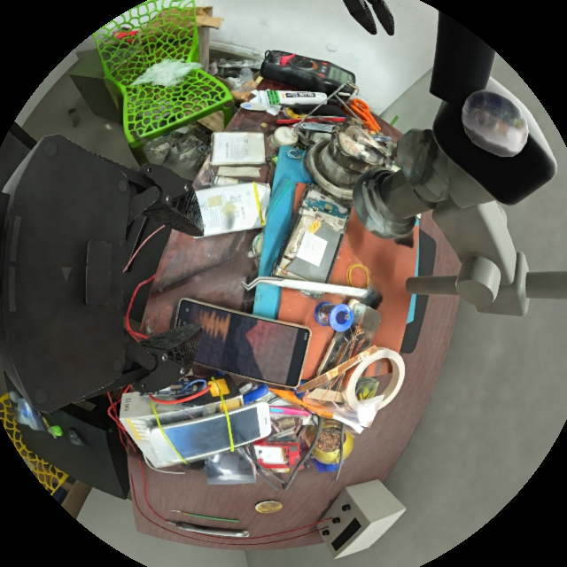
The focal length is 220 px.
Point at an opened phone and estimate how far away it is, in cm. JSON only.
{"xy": [306, 250], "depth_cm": 26.4}
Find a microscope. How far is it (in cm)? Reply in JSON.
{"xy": [462, 183], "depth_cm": 10.3}
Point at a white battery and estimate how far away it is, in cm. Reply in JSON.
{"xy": [252, 151], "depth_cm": 28.3}
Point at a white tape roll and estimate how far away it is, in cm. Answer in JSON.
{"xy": [395, 387], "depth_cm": 27.8}
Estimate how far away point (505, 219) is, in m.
0.133
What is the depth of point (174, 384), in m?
0.205
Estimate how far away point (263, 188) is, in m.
0.281
